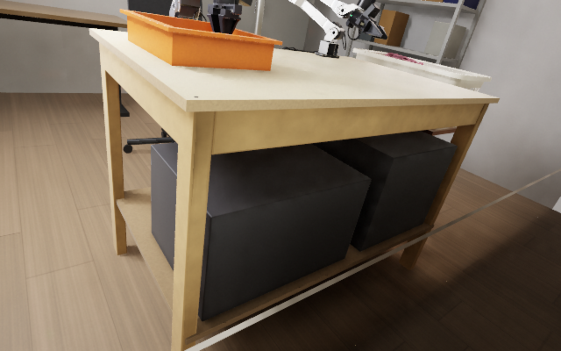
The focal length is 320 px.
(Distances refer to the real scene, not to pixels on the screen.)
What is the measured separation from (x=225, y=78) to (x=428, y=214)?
115.6 centimetres

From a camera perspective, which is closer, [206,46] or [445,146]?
[206,46]

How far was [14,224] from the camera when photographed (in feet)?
4.55

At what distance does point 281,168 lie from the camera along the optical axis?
94.8cm

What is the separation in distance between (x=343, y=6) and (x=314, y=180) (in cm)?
88.3

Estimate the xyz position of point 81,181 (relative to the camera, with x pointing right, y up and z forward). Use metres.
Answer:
(-1.084, -0.031, 1.767)

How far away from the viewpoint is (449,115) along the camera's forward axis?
42.23 inches

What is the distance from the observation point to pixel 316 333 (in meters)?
1.16

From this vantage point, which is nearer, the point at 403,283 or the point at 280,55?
the point at 280,55

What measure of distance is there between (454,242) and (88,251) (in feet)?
6.13

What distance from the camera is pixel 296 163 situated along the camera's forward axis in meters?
1.00

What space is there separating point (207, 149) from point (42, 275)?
104.6 centimetres

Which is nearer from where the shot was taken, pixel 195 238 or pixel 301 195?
pixel 195 238

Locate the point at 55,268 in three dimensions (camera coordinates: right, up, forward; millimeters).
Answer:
(-845, -351, 1216)

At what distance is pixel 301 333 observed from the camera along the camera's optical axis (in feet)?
3.78

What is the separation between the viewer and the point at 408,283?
4.856 feet

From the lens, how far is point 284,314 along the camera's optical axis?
1.21 metres

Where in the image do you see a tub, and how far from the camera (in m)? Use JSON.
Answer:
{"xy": [197, 50], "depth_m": 0.711}
